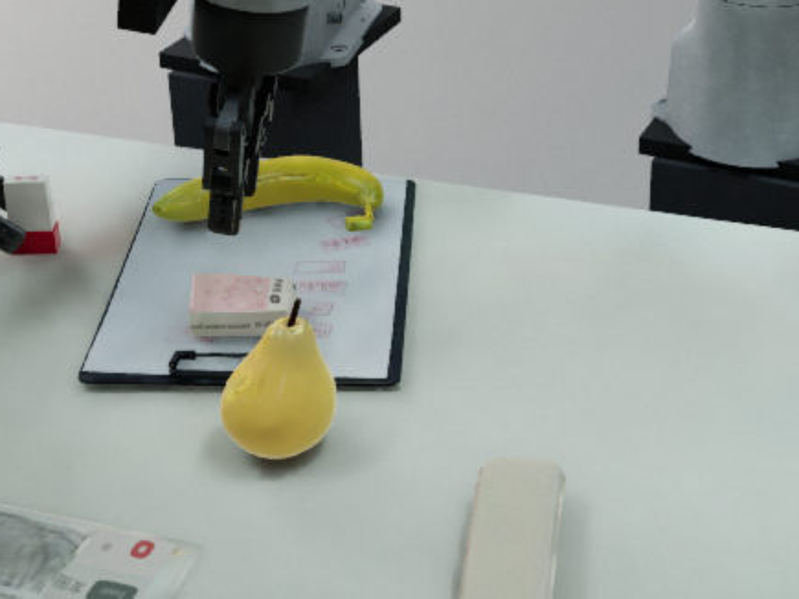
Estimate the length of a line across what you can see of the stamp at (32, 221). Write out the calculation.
Real span ≈ 6.7 cm
Endpoints: (27, 175), (37, 255)
Span in the image = √((37 − 27)² + (255 − 175)²) = 81 px
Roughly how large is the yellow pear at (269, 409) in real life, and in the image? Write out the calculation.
Real span ≈ 7.7 cm
Endpoints: (237, 444), (321, 355)
Span in the image = √((321 − 237)² + (444 − 355)²) = 122 px
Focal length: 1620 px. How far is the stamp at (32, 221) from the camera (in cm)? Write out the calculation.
Distance from the camera = focal length × real span / span in the image = 1620 × 6.7 / 81 = 134.0 cm
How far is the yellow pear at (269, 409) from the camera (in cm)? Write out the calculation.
Distance from the camera = focal length × real span / span in the image = 1620 × 7.7 / 122 = 102.2 cm
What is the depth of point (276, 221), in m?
1.316
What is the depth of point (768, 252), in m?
1.262
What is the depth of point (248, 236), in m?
1.294
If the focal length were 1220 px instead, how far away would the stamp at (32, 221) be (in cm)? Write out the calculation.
Distance from the camera = focal length × real span / span in the image = 1220 × 6.7 / 81 = 100.9 cm
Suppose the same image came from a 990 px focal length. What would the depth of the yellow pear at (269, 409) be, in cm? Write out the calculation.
Distance from the camera = focal length × real span / span in the image = 990 × 7.7 / 122 = 62.5 cm
